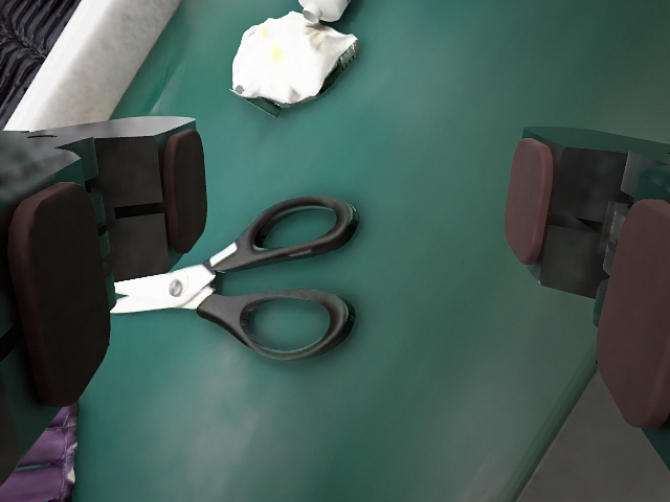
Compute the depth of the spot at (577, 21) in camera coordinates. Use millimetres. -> 236 millimeters
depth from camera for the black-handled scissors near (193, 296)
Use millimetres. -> 299 millimeters
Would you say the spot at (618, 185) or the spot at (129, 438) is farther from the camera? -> the spot at (129, 438)
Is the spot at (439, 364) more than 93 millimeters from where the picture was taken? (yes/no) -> yes
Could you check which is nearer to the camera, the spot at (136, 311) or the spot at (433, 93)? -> the spot at (433, 93)
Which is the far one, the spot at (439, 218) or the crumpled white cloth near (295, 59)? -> the crumpled white cloth near (295, 59)
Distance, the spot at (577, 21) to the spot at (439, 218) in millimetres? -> 114 millimeters
